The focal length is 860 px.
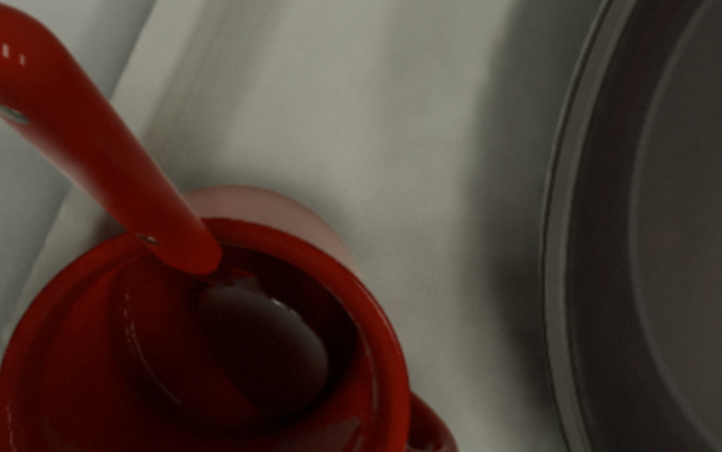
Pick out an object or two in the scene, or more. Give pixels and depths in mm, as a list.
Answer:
- red-handled utensil (267,328): 252 mm

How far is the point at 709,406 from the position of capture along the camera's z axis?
0.284 metres

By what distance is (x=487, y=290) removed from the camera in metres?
0.275

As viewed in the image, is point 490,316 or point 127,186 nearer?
point 127,186

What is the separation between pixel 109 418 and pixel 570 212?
136mm

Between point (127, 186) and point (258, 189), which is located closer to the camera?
point (127, 186)

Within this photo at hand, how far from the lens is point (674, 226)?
27.0 cm

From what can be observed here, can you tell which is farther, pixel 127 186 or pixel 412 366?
pixel 412 366

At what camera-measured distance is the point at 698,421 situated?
285 millimetres

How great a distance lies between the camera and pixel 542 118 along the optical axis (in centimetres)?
26.4

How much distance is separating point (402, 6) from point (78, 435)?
5.85 inches

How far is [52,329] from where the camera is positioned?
19.2cm

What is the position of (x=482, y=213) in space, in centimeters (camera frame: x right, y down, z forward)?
(3.8, -0.4, 26.9)

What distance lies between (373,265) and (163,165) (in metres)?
0.071

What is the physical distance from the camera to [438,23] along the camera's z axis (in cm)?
25.5

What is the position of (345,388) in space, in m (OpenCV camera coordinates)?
(-0.005, 0.048, 0.258)

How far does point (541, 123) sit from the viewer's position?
26.4 centimetres

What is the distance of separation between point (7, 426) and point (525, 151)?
16.3 centimetres
